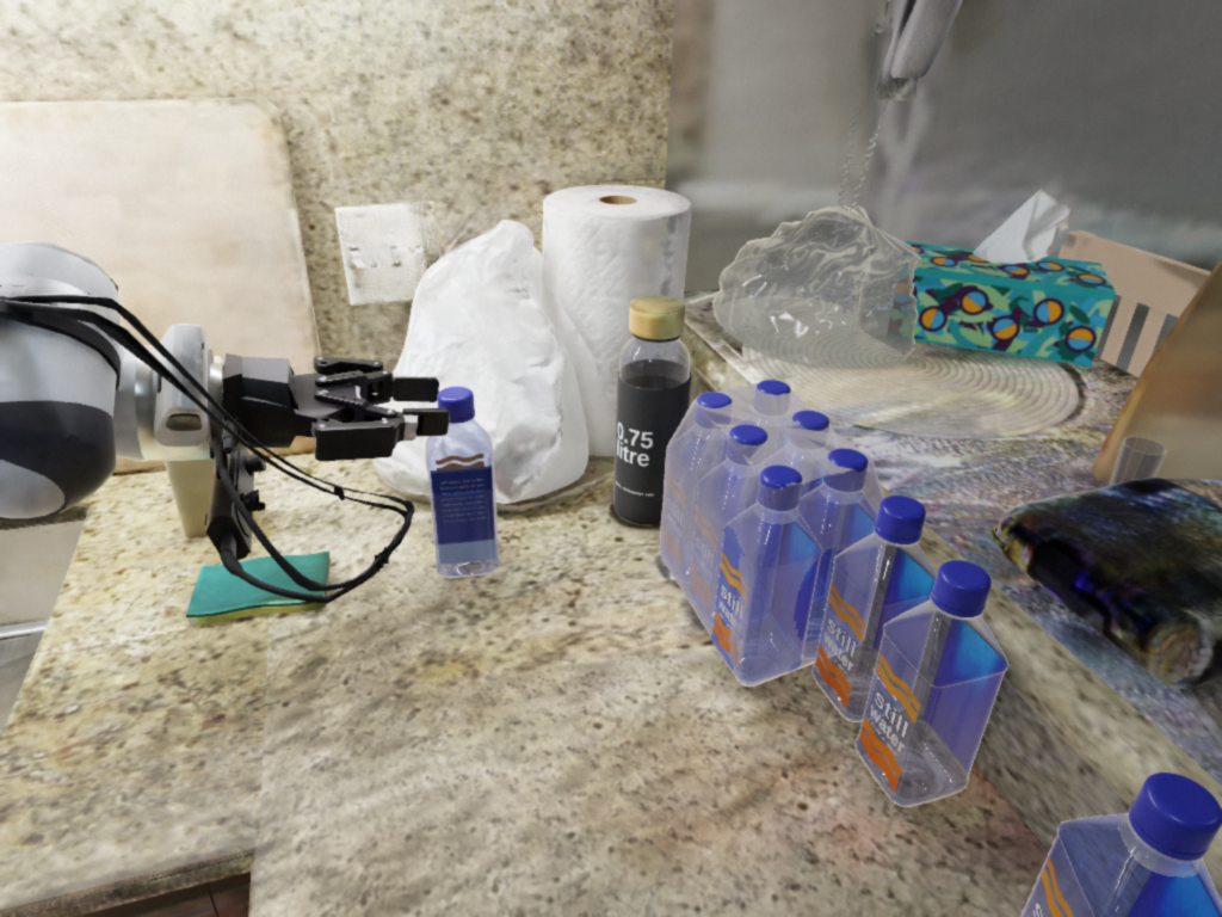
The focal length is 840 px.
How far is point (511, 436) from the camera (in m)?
0.841
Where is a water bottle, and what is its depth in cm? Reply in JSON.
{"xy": [474, 521], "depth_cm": 75.3}
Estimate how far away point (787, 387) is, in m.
0.744
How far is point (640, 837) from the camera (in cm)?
55.3
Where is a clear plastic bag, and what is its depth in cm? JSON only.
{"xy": [856, 276], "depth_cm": 91.2}
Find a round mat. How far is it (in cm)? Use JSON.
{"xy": [967, 380], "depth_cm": 89.9}
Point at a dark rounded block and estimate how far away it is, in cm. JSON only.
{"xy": [1158, 547], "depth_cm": 55.8}
